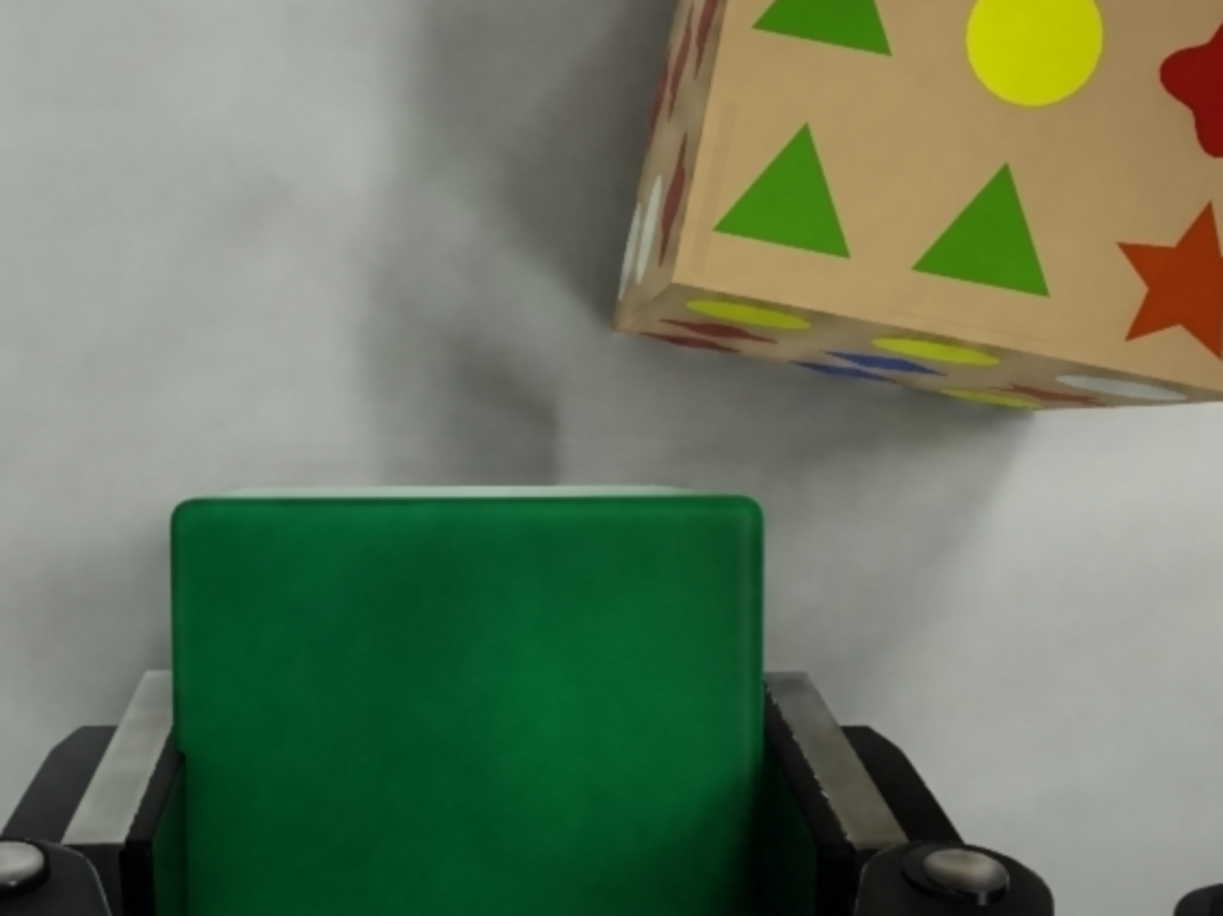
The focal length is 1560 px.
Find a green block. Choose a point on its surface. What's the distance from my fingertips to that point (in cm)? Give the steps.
Where the fingertips would meet: pixel (463, 758), depth ~ 15.5 cm
Green block: pixel (495, 802), depth ~ 13.0 cm
Forward = object depth - fingertip depth = 13.0 - 15.5 = -2.5 cm
Right of the fingertips ~ 0.2 cm
Down from the fingertips ~ 0.0 cm
Distance = sqrt(forward**2 + right**2 + down**2) = sqrt((-2.5)**2 + 0.2**2 + 0.0**2) = 2.5 cm
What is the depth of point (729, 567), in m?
0.129
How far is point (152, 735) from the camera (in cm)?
13.3
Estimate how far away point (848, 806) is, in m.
0.119
